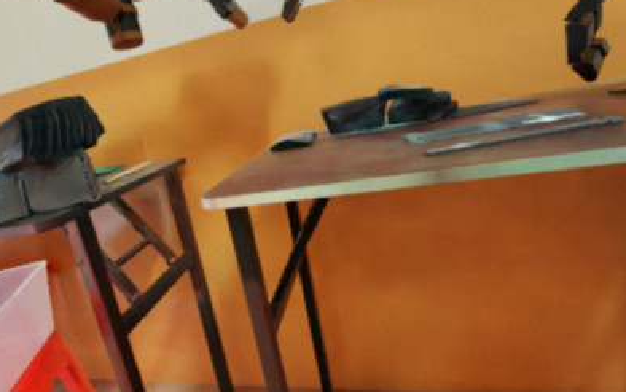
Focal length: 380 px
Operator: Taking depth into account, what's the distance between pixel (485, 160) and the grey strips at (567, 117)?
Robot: ~7.5 inches
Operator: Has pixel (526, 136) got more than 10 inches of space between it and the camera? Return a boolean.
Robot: True
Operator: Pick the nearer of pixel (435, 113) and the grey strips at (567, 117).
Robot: The grey strips at (567, 117)
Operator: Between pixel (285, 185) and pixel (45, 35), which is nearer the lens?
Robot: Pixel (285, 185)
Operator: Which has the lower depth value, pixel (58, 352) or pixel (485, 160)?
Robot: Pixel (485, 160)
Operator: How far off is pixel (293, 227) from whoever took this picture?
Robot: ~34.7 inches
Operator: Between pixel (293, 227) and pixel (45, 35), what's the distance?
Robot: ~33.1 inches
